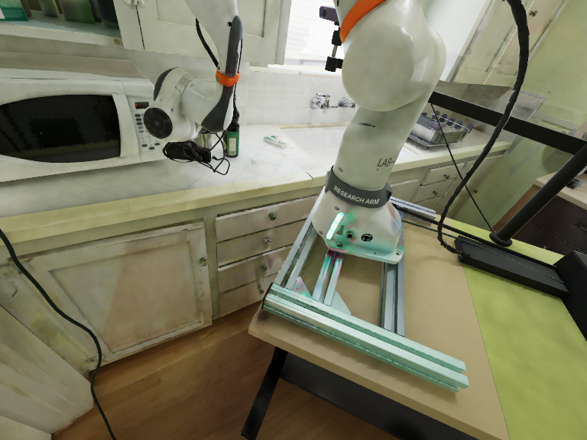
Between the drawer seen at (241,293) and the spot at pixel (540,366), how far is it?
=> ~1.095 m
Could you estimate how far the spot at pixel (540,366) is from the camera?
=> ~0.455 m
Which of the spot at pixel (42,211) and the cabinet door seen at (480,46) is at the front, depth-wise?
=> the spot at pixel (42,211)
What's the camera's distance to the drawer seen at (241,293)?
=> ~1.257 m
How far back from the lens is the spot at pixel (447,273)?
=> ~0.601 m
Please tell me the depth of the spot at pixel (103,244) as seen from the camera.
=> ~0.701 m
